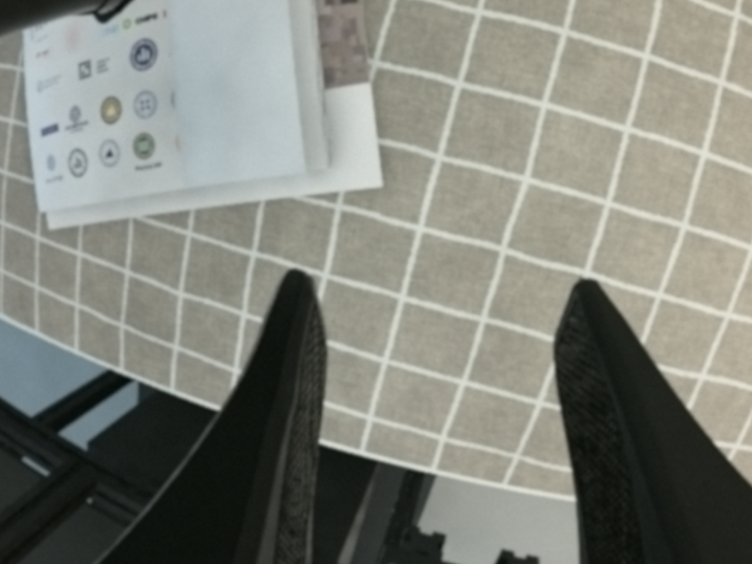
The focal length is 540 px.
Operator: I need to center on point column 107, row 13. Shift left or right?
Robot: It's left for point column 107, row 13.
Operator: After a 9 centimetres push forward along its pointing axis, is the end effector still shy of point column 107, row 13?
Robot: yes
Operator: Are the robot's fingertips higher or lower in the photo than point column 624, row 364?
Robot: In the photo, the robot's fingertips appear higher than point column 624, row 364.
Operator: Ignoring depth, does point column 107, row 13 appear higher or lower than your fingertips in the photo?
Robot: Point column 107, row 13 is higher in the photo.
